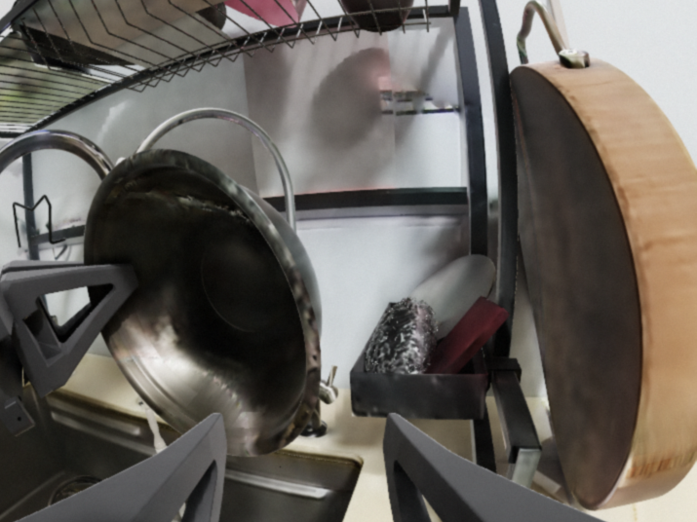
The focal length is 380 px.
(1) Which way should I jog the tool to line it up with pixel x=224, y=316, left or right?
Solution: Pixel x=224, y=316 is positioned to the gripper's left.
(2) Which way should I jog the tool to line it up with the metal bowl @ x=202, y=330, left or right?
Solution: The metal bowl @ x=202, y=330 is positioned to the gripper's left.
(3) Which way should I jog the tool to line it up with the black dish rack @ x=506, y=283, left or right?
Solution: The black dish rack @ x=506, y=283 is positioned to the gripper's right.
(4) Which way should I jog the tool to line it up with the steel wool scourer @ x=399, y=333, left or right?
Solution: The steel wool scourer @ x=399, y=333 is positioned to the gripper's right.
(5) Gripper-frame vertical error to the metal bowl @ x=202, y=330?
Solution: For the arm to point straight at the metal bowl @ x=202, y=330, its up/down shift in the gripper's frame is 0.026 m down.
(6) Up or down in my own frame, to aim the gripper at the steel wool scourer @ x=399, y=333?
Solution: In gripper coordinates, the vertical direction toward the steel wool scourer @ x=399, y=333 is down.
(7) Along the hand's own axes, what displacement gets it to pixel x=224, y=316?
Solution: The TCP reaches pixel x=224, y=316 after a tool-frame translation of 0.048 m left, 0.013 m down and 0.116 m forward.
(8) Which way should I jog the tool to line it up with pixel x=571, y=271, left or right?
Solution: Pixel x=571, y=271 is positioned to the gripper's right.
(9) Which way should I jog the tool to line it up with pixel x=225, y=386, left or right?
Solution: Pixel x=225, y=386 is positioned to the gripper's left.
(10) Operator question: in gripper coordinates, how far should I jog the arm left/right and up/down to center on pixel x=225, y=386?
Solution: To line the gripper up with pixel x=225, y=386 in its own frame, it should move 0.048 m left and 0.051 m down.
